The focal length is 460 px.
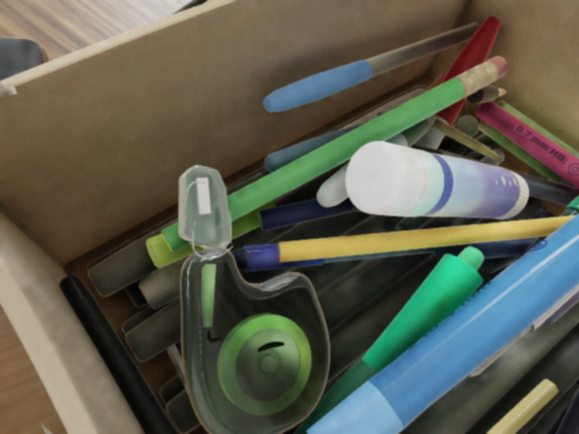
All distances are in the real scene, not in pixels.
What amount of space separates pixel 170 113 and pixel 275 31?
0.150 ft

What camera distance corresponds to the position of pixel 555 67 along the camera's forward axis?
20.9cm

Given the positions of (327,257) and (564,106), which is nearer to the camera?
(327,257)

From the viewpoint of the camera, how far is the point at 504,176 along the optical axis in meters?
0.17

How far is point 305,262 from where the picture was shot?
0.16m

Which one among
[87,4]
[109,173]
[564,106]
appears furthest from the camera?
[87,4]

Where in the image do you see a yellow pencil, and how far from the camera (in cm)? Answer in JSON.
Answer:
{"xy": [327, 244], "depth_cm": 15.2}

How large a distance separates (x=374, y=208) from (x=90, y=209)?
0.11 m

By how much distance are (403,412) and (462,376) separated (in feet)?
0.07

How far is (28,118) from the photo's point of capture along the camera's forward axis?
121mm

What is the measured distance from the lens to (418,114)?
173 mm

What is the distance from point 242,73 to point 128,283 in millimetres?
90

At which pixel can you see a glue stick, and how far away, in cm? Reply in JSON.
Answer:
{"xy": [451, 196], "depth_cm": 14.6}

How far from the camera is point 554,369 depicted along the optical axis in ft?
0.59

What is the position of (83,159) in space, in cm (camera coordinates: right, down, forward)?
(-6.7, -1.9, 14.8)

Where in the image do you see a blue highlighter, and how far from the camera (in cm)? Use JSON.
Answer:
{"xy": [530, 273], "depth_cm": 14.3}

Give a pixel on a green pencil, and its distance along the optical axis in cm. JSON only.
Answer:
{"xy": [481, 78], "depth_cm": 18.4}

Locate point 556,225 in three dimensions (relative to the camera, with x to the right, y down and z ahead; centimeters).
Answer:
(9.8, 0.3, 16.7)

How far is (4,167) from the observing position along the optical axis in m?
0.13

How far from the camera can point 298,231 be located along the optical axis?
0.618ft

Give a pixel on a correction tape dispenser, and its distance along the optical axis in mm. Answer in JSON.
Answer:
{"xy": [242, 333], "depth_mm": 135}

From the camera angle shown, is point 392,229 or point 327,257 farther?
point 392,229
